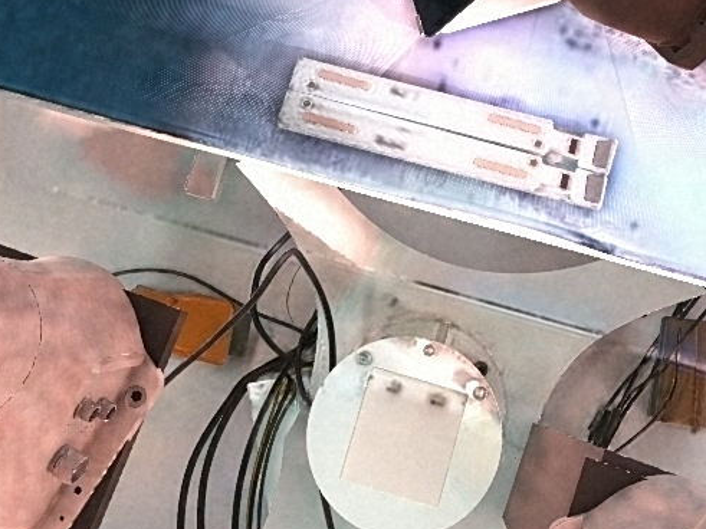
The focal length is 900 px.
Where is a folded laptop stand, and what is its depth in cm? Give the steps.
Location: (388, 104)
Endpoints: (286, 90), (608, 174)
Size in pixels = sqrt((608 - 286)^2 + (174 - 90)^2) = 333 px
True size: about 27.1 cm
Depth = focal length * true size / size in pixels = 900 * 27.1 / 333 = 73.2 cm
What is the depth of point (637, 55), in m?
0.76
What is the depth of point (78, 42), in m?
0.77
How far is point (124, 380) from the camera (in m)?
0.68
